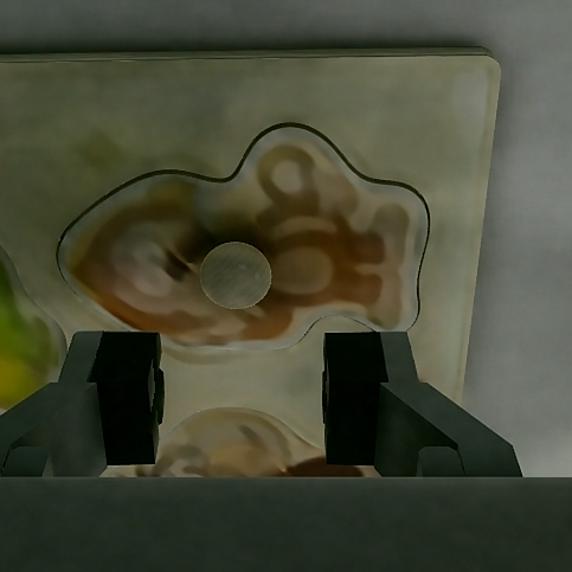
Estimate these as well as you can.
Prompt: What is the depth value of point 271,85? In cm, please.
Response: Roughly 15.8 cm from the viewpoint.

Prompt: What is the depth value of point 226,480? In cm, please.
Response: Roughly 11.4 cm from the viewpoint.

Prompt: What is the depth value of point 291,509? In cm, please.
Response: Roughly 10.8 cm from the viewpoint.

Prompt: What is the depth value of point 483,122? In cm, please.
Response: Roughly 16.1 cm from the viewpoint.

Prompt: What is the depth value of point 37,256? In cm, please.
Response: Roughly 17.6 cm from the viewpoint.

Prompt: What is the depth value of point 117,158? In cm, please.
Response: Roughly 16.5 cm from the viewpoint.

